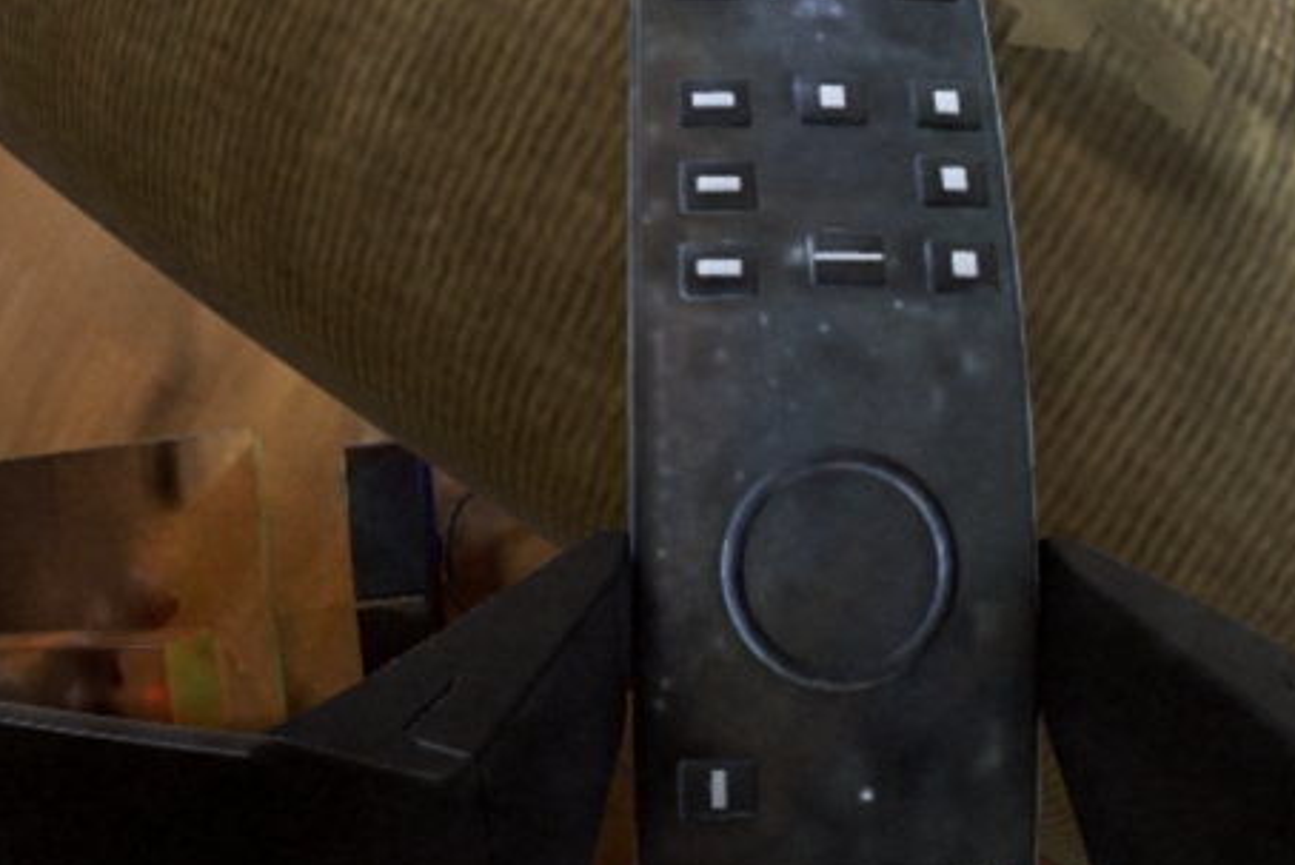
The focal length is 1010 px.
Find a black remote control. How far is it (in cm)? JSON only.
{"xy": [817, 535], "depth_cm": 9.9}
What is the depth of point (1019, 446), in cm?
10.0
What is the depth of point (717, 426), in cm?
9.9
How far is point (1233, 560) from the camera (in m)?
0.166
